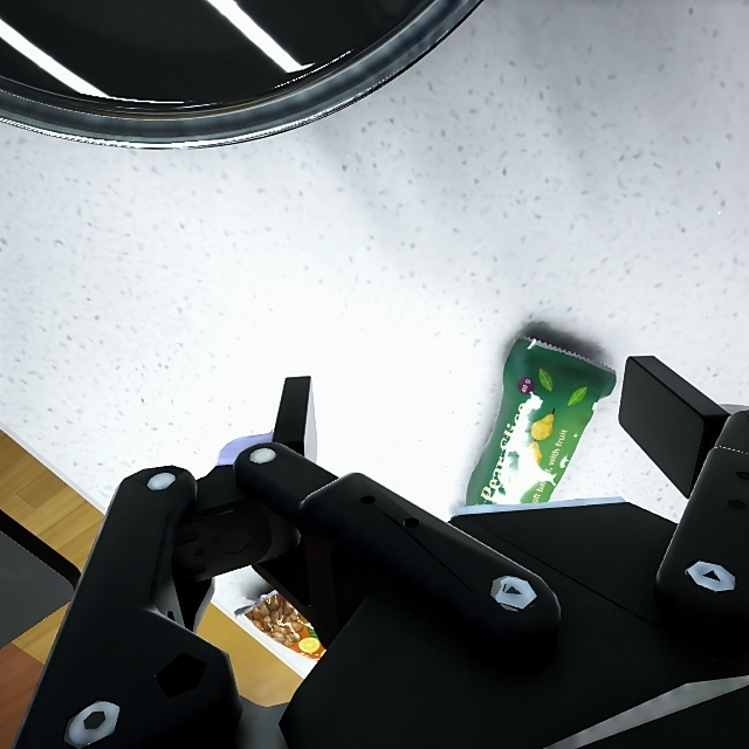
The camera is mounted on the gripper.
Q: After going 10 centimeters forward, am I still short of the green snack bar at column 545, row 440? Reply YES or NO.
A: NO
Q: Before grasping the green snack bar at column 545, row 440, what lateral and vertical alignment move is needed? (in cm) Reply in plain English.
A: The alignment correction needed for the green snack bar at column 545, row 440 in the gripper frame is 6 centimeters to the right and 7 centimeters down.
Q: What's the fingertip-to-target distance if the target is pixel column 14, row 203? (in cm) Reply in plain English.
A: Pixel column 14, row 203 is located 21 centimeters from the end effector's fingertips.
Q: find the forward offset of pixel column 287, row 287 from the fingertips along the gripper's pointing direction
(in cm) Reply in plain English.
A: In the gripper's forward direction, the gap from the tips to pixel column 287, row 287 measures 11 centimeters.
Q: Vertical offset of pixel column 460, row 391 w.r.t. gripper axis, tool frame. (in cm) Reply in plain English.
A: Seen from the wrist camera, pixel column 460, row 391 sits off the gripper axis vertically, at 6 centimeters down.
